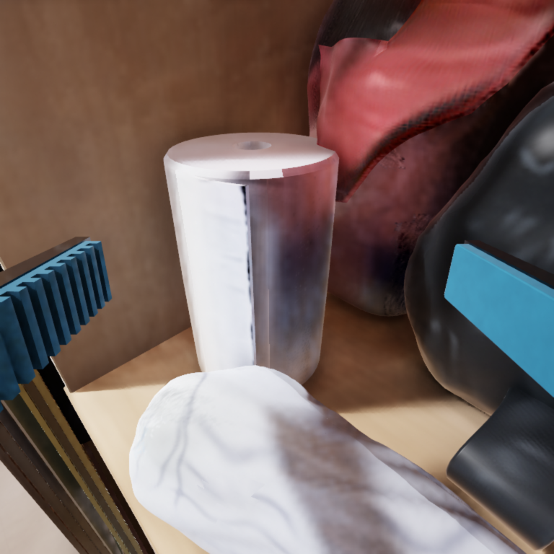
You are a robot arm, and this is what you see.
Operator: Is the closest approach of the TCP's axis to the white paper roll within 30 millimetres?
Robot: Yes
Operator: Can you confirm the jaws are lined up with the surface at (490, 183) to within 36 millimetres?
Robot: No
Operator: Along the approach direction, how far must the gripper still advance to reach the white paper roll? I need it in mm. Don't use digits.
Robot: Fifty millimetres
